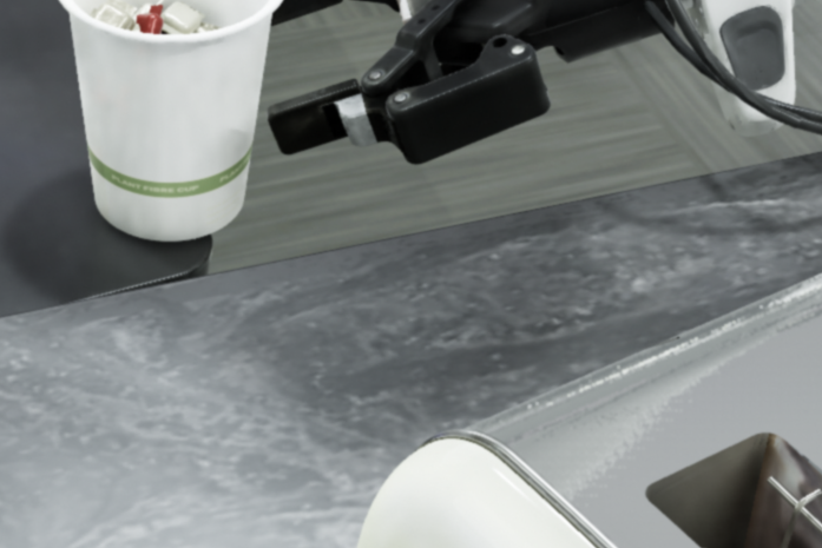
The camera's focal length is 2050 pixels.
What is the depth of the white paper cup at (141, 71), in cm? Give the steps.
Actual size ~ 7.4 cm
Endpoints: (75, 58), (259, 96)
Apparent size = sqrt((259 - 75)**2 + (96 - 58)**2) = 188 px
Distance from the camera = focal length * actual size / apparent size = 2050 * 7.4 / 188 = 80.7 cm
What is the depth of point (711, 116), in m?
2.42
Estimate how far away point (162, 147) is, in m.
0.80
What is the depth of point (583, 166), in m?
2.33
